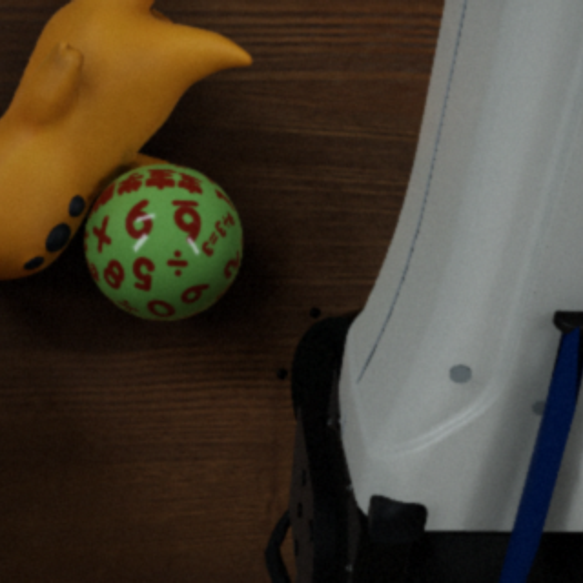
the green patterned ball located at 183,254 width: 65 mm
